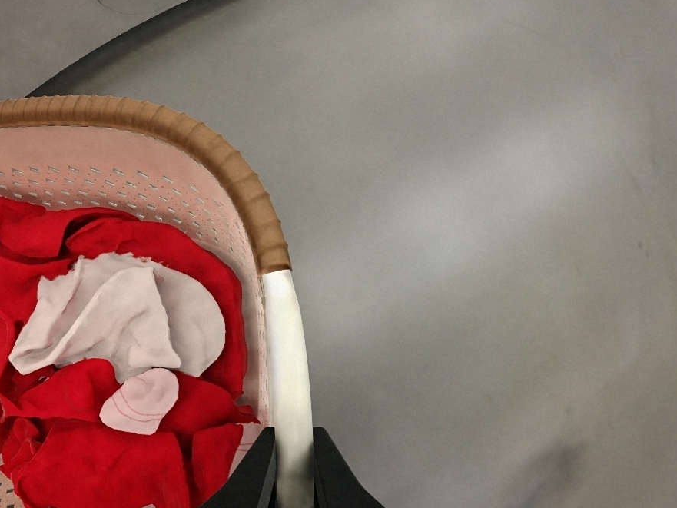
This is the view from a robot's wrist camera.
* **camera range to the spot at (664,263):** 0.358 m.
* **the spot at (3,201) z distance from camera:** 0.170 m.
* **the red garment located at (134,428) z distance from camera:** 0.163 m.
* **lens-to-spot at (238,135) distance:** 0.329 m.
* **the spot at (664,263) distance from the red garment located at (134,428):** 0.512 m.
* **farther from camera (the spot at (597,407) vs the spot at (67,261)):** The spot at (597,407).
